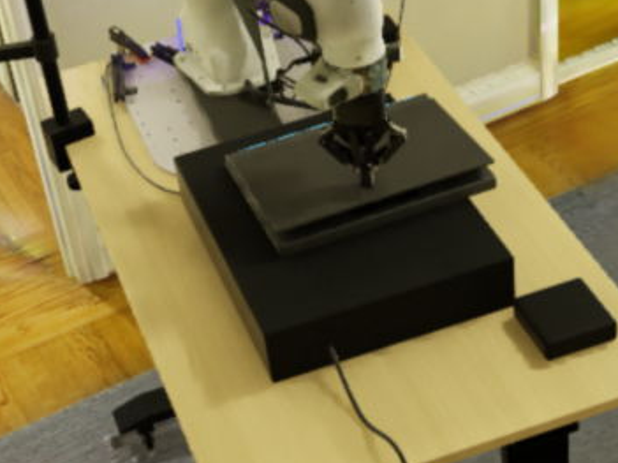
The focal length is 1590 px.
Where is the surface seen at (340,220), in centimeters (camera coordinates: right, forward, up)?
(4.6, 232.4, 1.5)

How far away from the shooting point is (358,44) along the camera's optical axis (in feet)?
7.056

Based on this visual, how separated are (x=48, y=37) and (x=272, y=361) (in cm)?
78.6

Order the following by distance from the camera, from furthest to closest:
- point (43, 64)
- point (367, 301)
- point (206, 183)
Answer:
point (43, 64)
point (206, 183)
point (367, 301)

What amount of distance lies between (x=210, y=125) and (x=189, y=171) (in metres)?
0.247

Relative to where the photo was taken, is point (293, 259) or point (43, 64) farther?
point (43, 64)

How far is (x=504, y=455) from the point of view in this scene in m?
2.243

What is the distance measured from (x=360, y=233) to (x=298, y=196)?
107 mm

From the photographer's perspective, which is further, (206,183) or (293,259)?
(206,183)

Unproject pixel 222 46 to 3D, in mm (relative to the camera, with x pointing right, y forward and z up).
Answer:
(-150, 2772, 321)

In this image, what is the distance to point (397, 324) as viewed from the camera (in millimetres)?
2250

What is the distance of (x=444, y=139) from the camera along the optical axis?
7.939 ft

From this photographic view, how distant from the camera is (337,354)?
7.361ft

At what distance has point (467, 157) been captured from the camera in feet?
7.769

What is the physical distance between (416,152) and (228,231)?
1.010ft

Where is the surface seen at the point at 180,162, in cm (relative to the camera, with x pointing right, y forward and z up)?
(-20.5, 252.9, 11.0)

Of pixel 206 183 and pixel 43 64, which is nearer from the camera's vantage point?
pixel 206 183

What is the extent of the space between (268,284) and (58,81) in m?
0.677

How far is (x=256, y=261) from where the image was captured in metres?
2.309

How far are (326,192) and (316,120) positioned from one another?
0.263 metres

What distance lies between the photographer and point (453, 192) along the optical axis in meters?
2.352

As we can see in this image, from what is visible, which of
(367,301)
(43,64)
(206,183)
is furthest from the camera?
(43,64)

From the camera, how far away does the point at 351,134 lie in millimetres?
2273
